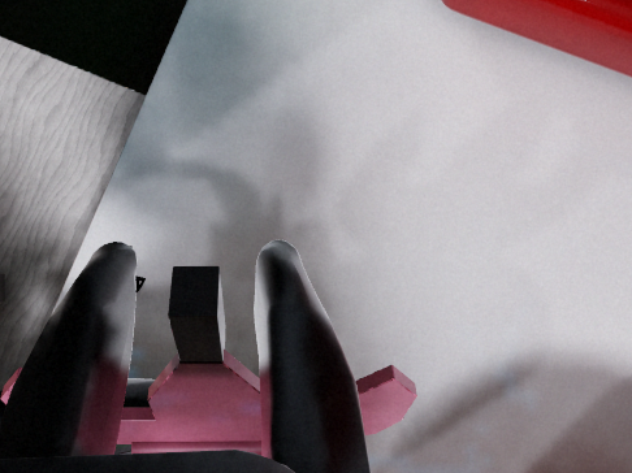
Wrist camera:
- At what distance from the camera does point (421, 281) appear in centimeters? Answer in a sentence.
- I'd say 27.6 cm.
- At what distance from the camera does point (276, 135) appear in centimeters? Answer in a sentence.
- I'd say 27.0 cm.
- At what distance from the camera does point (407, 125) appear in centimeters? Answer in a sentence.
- I'd say 27.6 cm.
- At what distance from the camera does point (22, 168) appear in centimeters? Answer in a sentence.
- I'd say 28.7 cm.
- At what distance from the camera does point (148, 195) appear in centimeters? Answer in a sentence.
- I'd say 26.4 cm.
